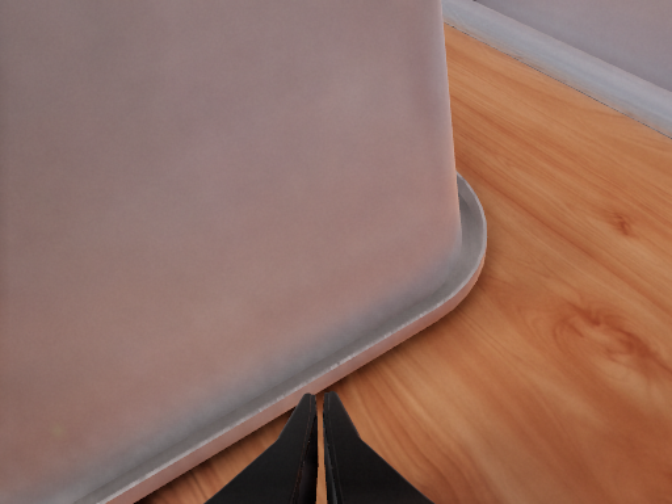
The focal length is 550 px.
**Follow the gripper's pointing line: does it get within 4cm of the spot at (210, 462)? Format: JSON**
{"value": false}

**How close are the fingertips to the spot at (126, 84), distance-wise? (Unit: cm) Format: JSON**
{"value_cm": 8.9}

**The spot at (553, 1) is to the right of the end effector, true? Format: JSON**
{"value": true}

**how much further forward from the fingertips to the spot at (210, 462)
(Unit: cm) Format: JSON**
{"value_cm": 1.2}

**In this picture, how far from the camera is the spot at (553, 1)? (Unit: cm) Format: JSON**
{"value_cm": 38.6}

